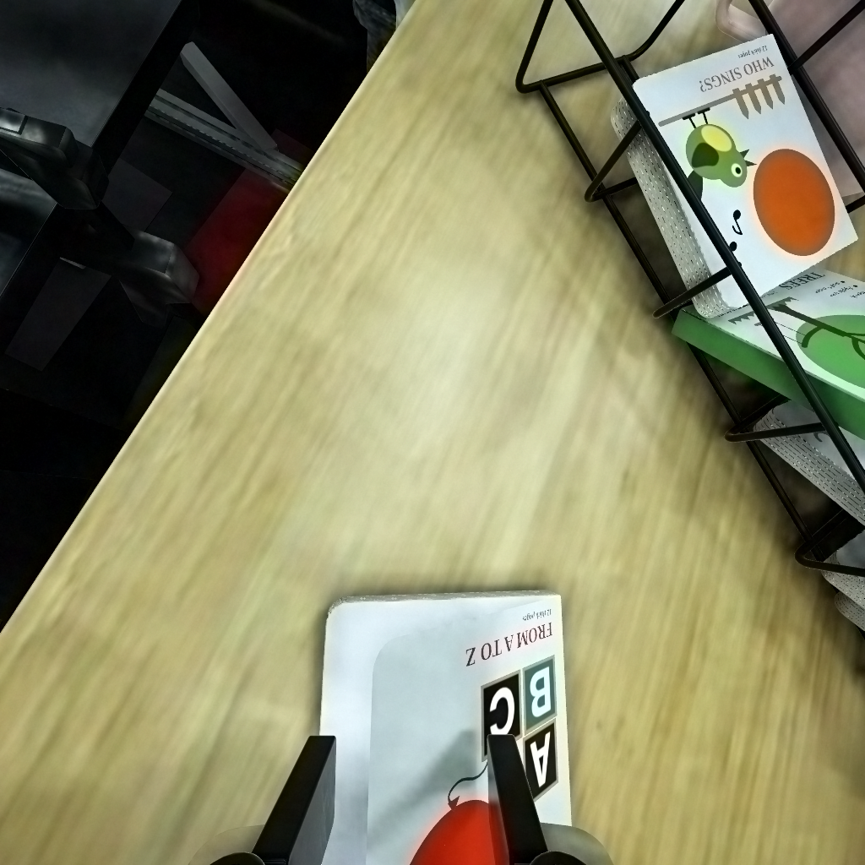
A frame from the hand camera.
The in-plane displacement between the gripper axis and the black wire book rack at [791, 361] amounts to 5 inches to the right and 5 inches up.
The left-right offset of the spot at [5, 295] with respect to the end effector is 8 inches to the left.
Along where the gripper points, the separation between its tips and the black wire book rack at [791, 361] is 1 inch.
To be in line with the spot at [95, 824], the fingertips should slide 4 inches to the left.
